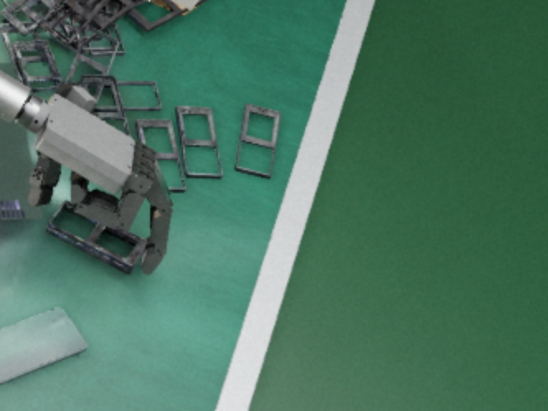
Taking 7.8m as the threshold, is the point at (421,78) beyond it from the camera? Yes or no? No
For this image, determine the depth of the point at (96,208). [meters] Approximately 3.11m
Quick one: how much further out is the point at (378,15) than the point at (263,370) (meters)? Approximately 0.49m
